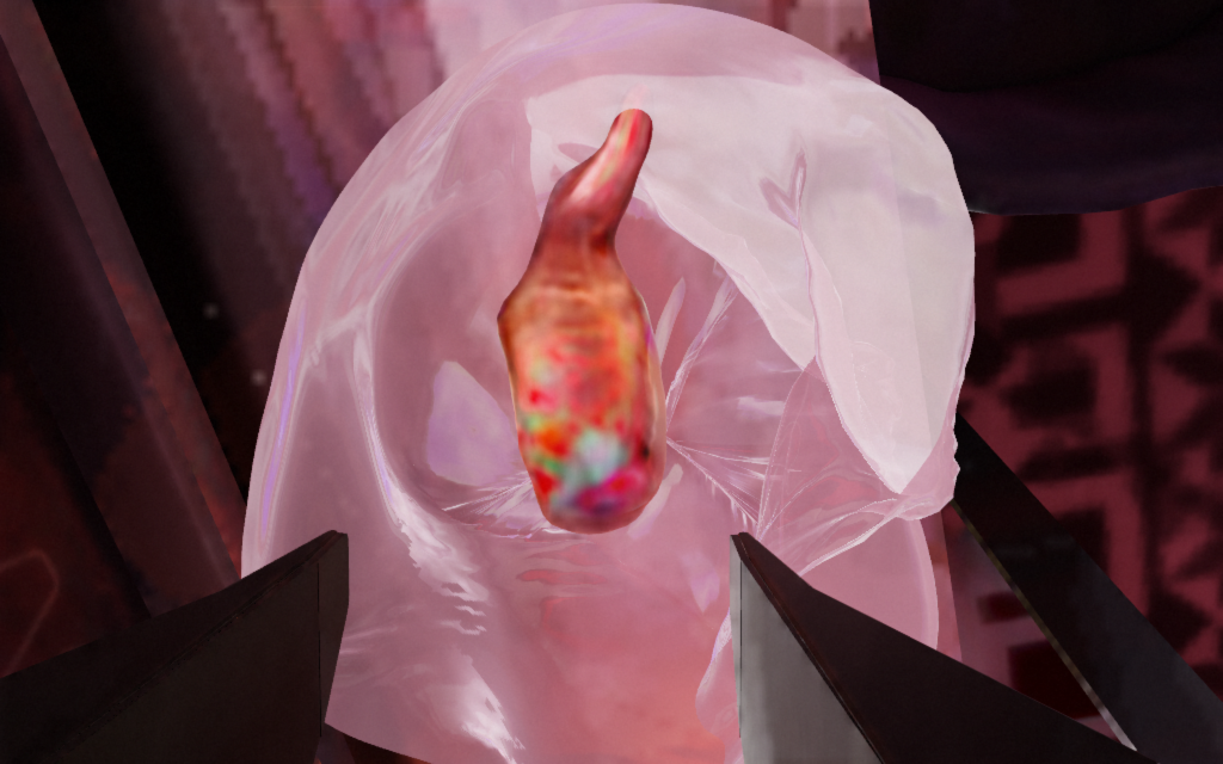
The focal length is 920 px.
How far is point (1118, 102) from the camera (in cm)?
63.9
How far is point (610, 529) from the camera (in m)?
0.31
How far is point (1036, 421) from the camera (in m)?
1.19
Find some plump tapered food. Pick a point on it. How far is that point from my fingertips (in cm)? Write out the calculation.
Where the fingertips would meet: pixel (541, 620), depth ≈ 13.8 cm
Plump tapered food: pixel (600, 371), depth ≈ 27.5 cm
Ahead = object depth - fingertip depth = 27.5 - 13.8 = 13.7 cm
Right of the fingertips ≈ 0.7 cm
Down from the fingertips ≈ -3.9 cm
Total distance = √(ahead² + right² + down²) = √(13.7² + 0.7² + (-3.9)²) = 14.3 cm
